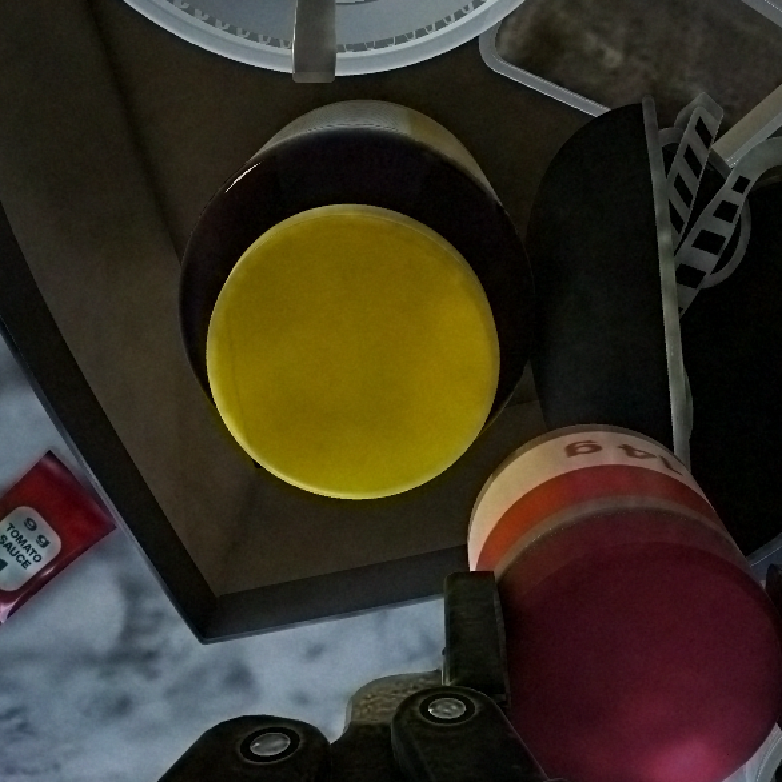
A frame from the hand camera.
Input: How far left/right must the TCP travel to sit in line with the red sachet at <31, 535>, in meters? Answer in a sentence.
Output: I need to move sideways to line up with the red sachet at <31, 535>, and the move is 0.164 meters to the left.
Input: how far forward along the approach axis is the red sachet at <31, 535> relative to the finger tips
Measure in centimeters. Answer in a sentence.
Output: Ignoring sideways offset, the red sachet at <31, 535> is ahead of the fingertips along the gripper's axis by 21.5 centimeters.
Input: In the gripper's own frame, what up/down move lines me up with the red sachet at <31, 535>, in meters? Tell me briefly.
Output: Shift 0.068 meters down.
